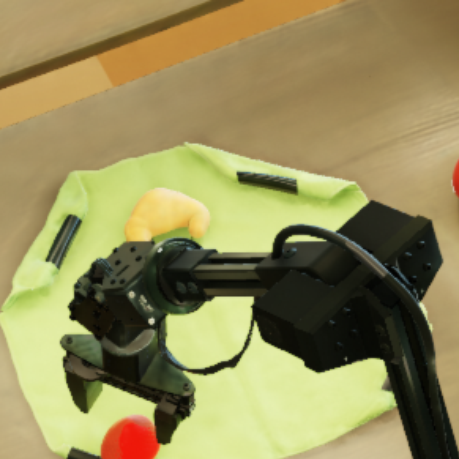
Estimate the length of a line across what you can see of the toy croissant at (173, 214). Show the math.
Physical span ≈ 5.9 cm
Endpoints: (130, 214), (209, 214)
Apparent span = 209 − 130 = 79 px
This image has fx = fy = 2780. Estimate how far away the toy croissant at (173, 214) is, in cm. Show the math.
Depth = focal length × physical span / apparent span = 2780 × 5.9 / 79 = 207.6 cm
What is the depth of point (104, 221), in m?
2.106
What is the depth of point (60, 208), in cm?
210.1
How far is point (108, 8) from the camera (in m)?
2.060
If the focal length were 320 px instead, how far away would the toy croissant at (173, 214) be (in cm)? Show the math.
Depth = focal length × physical span / apparent span = 320 × 5.9 / 79 = 23.9 cm
